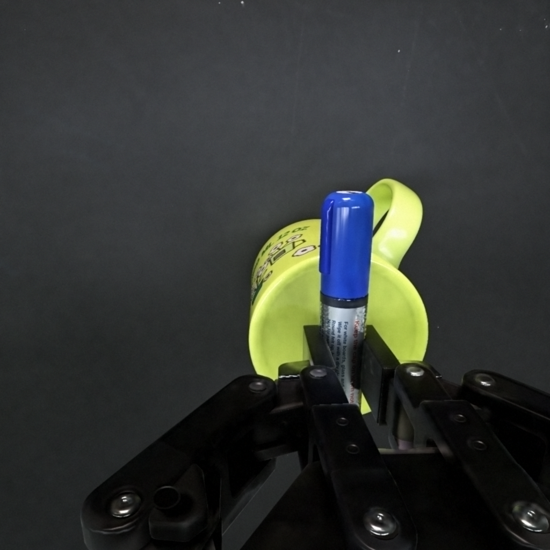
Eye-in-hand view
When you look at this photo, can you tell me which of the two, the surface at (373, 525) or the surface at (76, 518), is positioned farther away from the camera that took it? The surface at (76, 518) sits farther back.
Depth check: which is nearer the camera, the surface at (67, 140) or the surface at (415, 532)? Should be the surface at (415, 532).
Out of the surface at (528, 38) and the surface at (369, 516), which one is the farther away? The surface at (528, 38) is farther.
